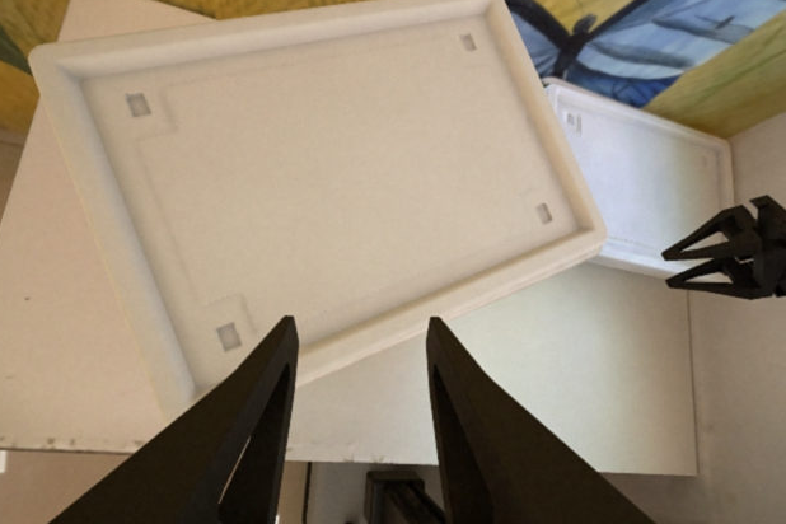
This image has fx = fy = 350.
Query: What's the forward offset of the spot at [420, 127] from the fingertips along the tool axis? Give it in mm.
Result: 289mm
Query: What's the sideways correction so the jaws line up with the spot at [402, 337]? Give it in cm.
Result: right: 3.3cm
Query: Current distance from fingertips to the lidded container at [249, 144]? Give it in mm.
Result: 254mm
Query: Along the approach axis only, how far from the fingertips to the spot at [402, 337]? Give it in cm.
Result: 12.4cm
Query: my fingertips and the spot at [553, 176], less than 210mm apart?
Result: no
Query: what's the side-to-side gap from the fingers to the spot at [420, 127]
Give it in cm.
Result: right: 5.4cm
